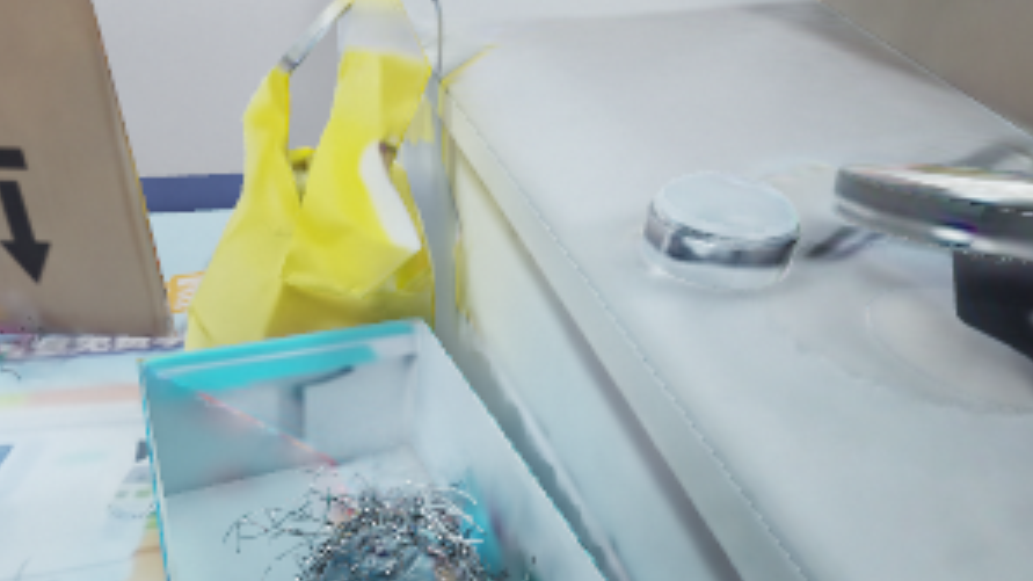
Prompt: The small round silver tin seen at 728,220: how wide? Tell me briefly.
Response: 5.7 centimeters wide.

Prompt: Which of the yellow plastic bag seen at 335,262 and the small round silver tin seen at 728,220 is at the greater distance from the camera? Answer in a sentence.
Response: My answer is the yellow plastic bag.

